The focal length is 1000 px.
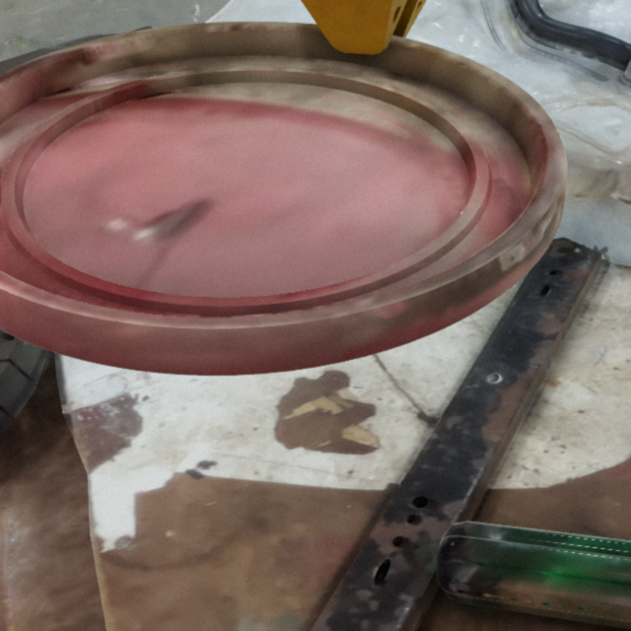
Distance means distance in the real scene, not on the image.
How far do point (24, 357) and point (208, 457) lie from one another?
5.15 inches

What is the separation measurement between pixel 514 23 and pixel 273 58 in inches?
10.60

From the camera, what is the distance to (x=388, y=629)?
1.022 feet

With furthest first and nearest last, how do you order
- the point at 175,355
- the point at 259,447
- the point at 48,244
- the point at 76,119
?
the point at 259,447 → the point at 76,119 → the point at 48,244 → the point at 175,355

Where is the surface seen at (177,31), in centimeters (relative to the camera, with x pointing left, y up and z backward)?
(4.0, 8.3, -29.1)

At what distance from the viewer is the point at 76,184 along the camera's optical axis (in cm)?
24.1

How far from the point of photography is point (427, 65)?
0.918 feet

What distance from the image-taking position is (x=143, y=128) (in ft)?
0.86

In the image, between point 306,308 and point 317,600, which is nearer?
point 306,308

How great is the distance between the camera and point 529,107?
0.25 metres

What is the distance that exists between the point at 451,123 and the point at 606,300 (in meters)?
0.22

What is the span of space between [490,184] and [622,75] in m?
0.30

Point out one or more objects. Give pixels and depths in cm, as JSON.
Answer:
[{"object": "green handled screwdriver", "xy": [595, 575], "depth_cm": 29.4}, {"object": "black metal bar", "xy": [391, 601], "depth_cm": 32.0}]

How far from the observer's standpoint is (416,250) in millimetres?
215

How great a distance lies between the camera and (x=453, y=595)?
1.045 ft

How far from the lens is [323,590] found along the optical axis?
0.34 m

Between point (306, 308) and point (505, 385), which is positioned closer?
point (306, 308)

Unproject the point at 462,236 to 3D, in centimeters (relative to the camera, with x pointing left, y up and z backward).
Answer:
(-3.2, 1.7, -21.5)
